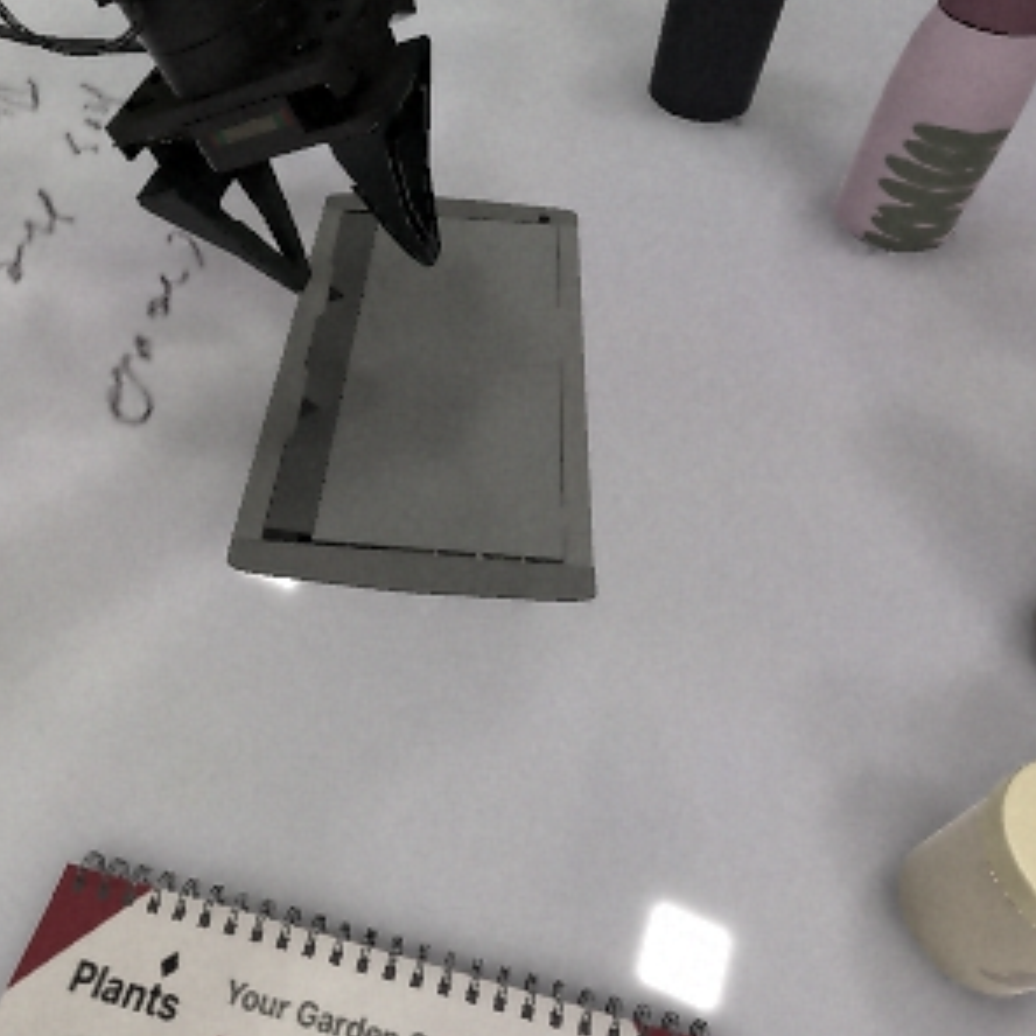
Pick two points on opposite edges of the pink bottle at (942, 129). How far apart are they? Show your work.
Actual size ≈ 7.0 cm
Opposite edges: (879, 98), (997, 157)
Apparent size = √((997 − 879)² + (157 − 98)²) = 132 px
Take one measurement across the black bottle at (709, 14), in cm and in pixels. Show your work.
Actual size ≈ 7.0 cm
Opposite edges: (669, 1), (772, 35)
Apparent size = √((772 − 669)² + (35 − 1)²) = 108 px
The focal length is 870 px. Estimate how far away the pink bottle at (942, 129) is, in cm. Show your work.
Depth = focal length × actual size / apparent size = 870 × 7.0 / 132 = 46.1 cm
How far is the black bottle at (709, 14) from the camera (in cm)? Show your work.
Depth = focal length × actual size / apparent size = 870 × 7.0 / 108 = 56.4 cm
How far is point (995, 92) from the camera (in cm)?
43.7
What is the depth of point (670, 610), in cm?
35.5
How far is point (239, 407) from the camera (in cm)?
41.8
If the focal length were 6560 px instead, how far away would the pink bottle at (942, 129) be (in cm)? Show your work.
Depth = focal length × actual size / apparent size = 6560 × 7.0 / 132 = 347.9 cm
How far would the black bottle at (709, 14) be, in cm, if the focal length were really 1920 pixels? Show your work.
Depth = focal length × actual size / apparent size = 1920 × 7.0 / 108 = 124.4 cm
